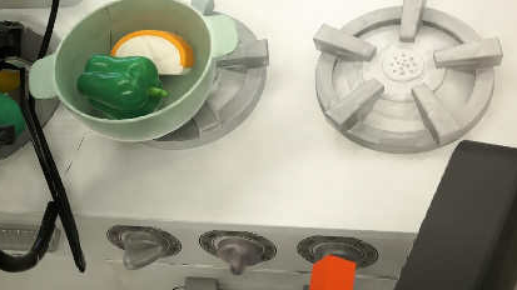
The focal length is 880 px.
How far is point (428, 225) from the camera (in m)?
0.34
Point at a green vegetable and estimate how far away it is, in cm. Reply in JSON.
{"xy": [107, 76], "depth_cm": 63.2}
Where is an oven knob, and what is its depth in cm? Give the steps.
Location: (135, 259)
Edges: (125, 250), (166, 250)
Span in pixels = 166 − 125 = 41 px
Actual span ≈ 3.3 cm
Distance = focal length × actual span ÷ span in pixels = 880 × 3.3 ÷ 41 = 70.8 cm
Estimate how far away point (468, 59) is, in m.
0.64
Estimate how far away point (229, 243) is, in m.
0.65
